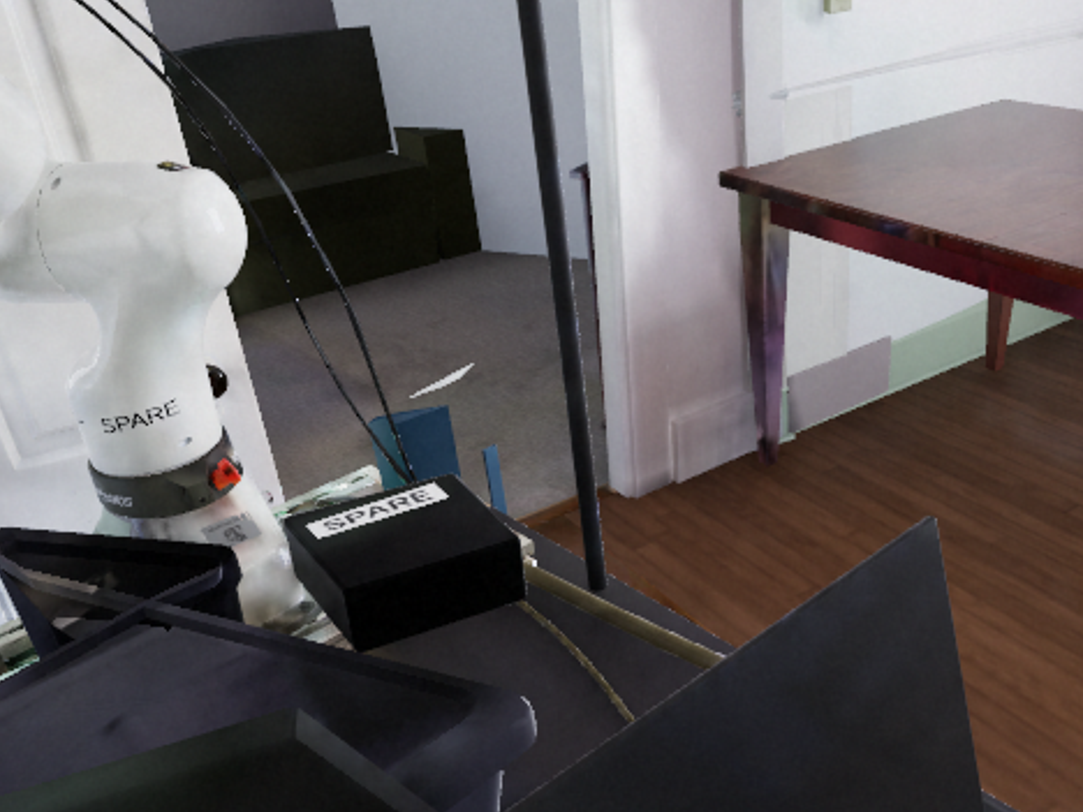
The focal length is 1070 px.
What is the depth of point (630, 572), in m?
2.442
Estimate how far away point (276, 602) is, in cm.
93.7
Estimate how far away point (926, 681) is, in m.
0.530
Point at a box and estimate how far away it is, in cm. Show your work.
Pixel: (420, 535)
Edge pixels: (305, 589), (515, 533)
Apparent size = √((515 − 305)² + (589 − 533)²) = 217 px
Actual size ≈ 15.4 cm
Depth = focal length × actual size ÷ apparent size = 1070 × 15.4 ÷ 217 = 75.9 cm
